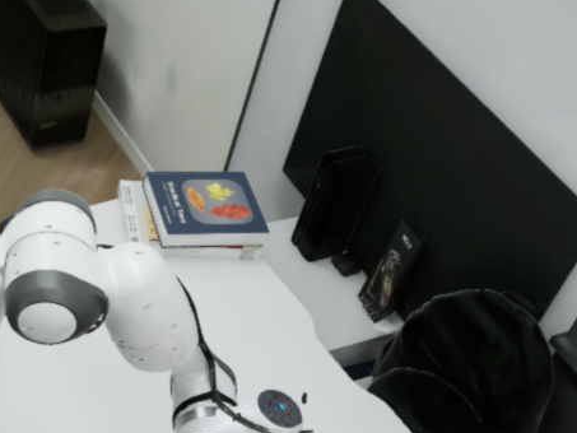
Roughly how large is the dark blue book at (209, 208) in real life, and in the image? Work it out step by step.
True size ≈ 24.4 cm
Edges: (150, 210), (259, 208)
Apparent size = √((259 − 150)² + (210 − 208)²) = 109 px
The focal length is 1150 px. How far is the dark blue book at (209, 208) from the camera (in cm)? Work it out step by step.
Depth = focal length × true size / apparent size = 1150 × 24.4 / 109 = 257.4 cm
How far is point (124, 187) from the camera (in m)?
2.591
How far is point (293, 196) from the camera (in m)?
3.085
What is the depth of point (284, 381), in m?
2.317
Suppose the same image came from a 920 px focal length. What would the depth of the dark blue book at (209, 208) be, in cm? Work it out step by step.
Depth = focal length × true size / apparent size = 920 × 24.4 / 109 = 205.9 cm
